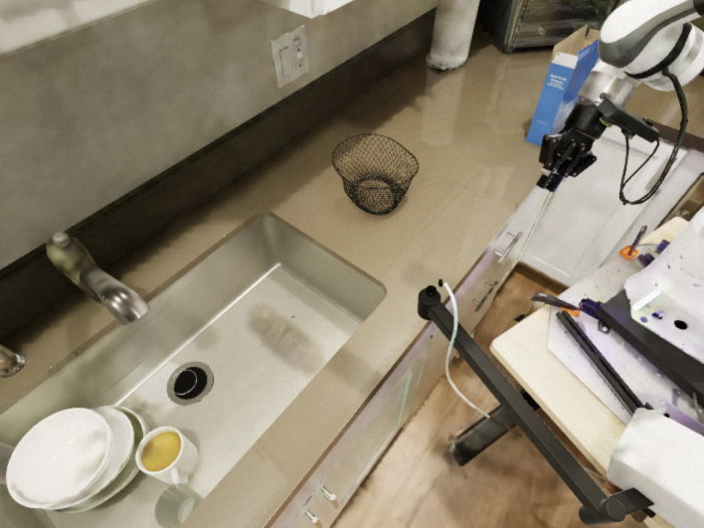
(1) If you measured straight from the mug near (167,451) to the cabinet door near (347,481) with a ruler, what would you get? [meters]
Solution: 0.560 meters.
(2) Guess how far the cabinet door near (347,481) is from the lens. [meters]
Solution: 1.156 meters.
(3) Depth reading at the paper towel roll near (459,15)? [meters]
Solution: 1.227 meters.
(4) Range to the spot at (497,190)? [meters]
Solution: 1.005 meters.
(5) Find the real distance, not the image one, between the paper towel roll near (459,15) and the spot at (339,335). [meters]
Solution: 1.015 meters.
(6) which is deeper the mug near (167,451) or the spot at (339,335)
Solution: The spot at (339,335).
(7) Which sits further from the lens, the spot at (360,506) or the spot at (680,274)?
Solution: The spot at (360,506).
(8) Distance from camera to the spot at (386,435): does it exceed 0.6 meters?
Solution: Yes.
